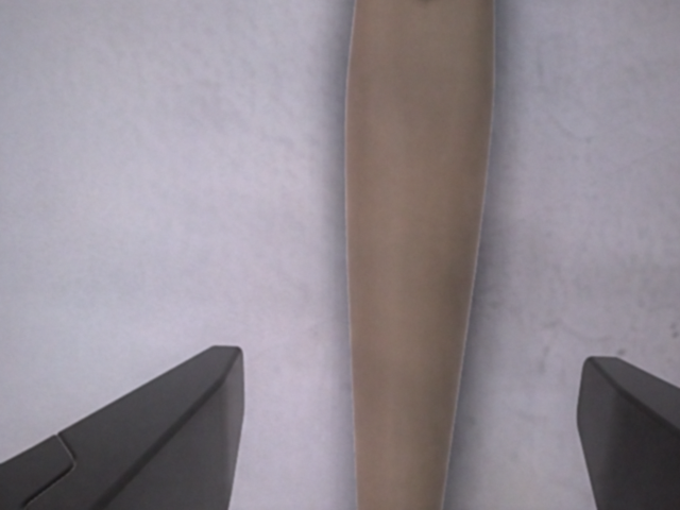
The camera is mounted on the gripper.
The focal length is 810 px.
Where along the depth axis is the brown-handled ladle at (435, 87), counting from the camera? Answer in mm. Approximately 125 millimeters.
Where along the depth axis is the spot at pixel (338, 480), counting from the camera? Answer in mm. Approximately 167 millimeters.
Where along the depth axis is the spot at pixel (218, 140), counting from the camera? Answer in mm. Approximately 146 millimeters.
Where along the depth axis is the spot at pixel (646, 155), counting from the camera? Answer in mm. Approximately 145 millimeters.
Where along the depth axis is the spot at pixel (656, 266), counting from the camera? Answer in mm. Approximately 151 millimeters.
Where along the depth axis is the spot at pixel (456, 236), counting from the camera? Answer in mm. Approximately 133 millimeters.
